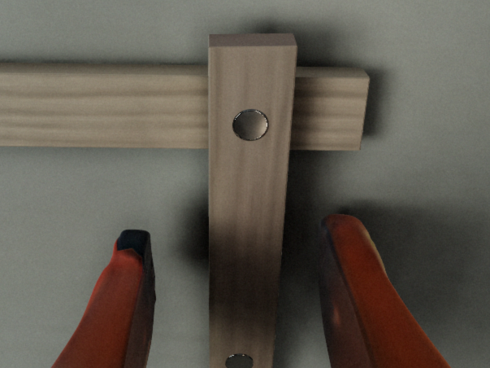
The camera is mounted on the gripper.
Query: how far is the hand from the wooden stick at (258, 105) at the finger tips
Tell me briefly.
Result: approx 0.038 m
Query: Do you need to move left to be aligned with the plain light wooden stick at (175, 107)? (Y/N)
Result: Y.
